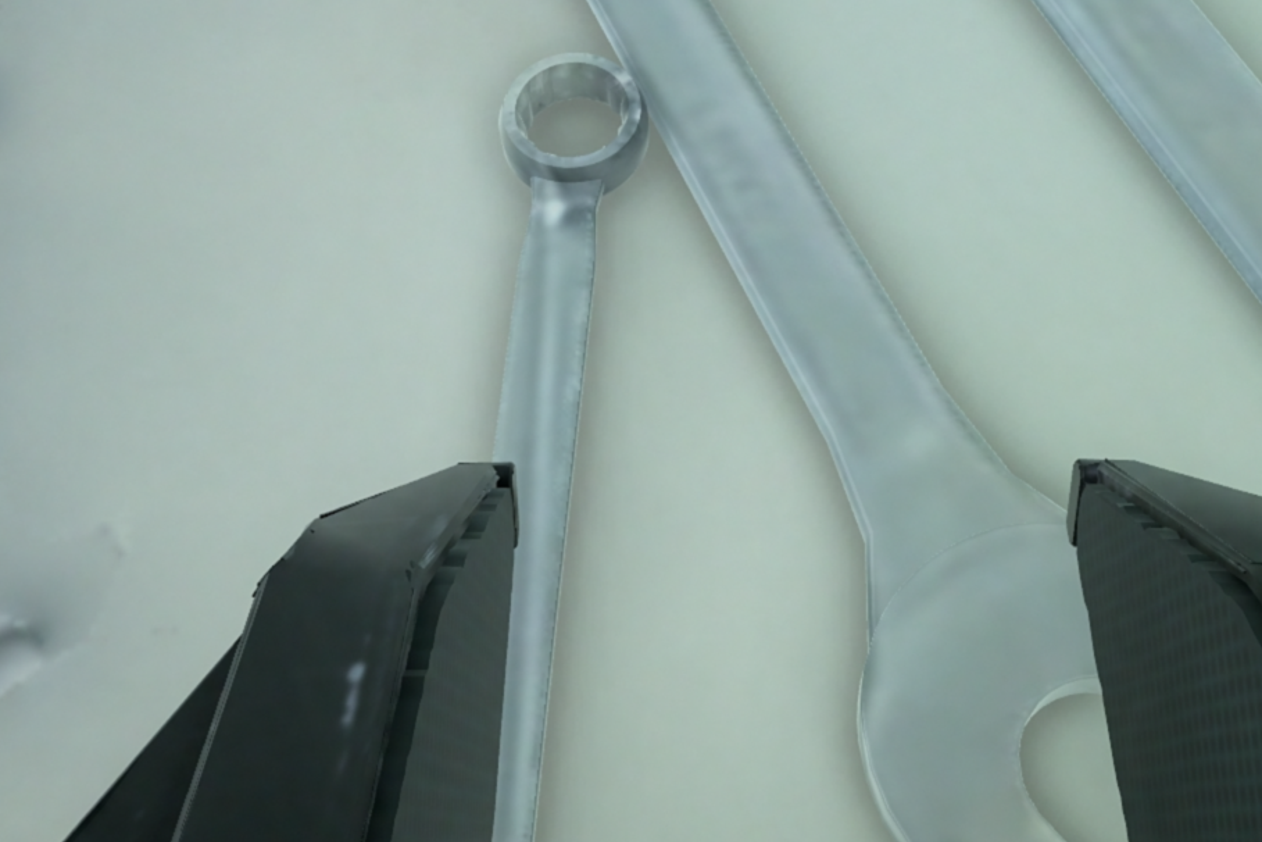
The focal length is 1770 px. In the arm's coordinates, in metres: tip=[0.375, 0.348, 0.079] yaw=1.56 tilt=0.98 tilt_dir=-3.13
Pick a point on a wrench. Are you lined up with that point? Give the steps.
Wrench: at (991, 623)
Spot straight below the gripper: (772, 789)
Gap right in the image ≈ 0.023 m
Gap up in the image ≈ 0.015 m
Image right, in the arm's axes = (cos(yaw), sin(yaw)) = (cos(1.56), sin(1.56)) = (0.011, 1.000)
Image up, in the arm's axes = (-sin(yaw), cos(yaw)) = (-1.000, 0.011)
Move = gap right × image right + gap up × image up = 0.023 × (0.011, 1.000) + 0.015 × (-1.000, 0.011) = (-0.015, 0.023) m
New position = tip + move = (0.375, 0.348) + (-0.015, 0.023) = (0.360, 0.371) m
Distance to move = √((-0.015)² + 0.023²) = 0.027 m
Lined up (within 0.02 m)? 0.027 ≥ 0.02, so no
